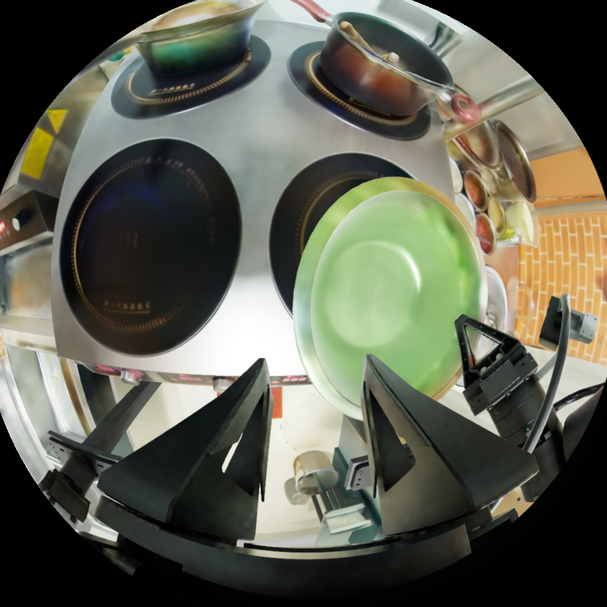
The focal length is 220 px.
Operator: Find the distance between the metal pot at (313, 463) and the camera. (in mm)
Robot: Estimated at 1227 mm.
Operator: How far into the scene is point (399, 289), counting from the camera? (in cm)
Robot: 24.3 cm.
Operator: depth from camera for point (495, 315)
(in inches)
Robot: Close to 21.5 in.
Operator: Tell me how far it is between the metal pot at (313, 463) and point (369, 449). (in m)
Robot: I get 1.537 m.
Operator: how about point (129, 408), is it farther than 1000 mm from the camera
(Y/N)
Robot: N
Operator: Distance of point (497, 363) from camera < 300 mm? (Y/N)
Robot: Y
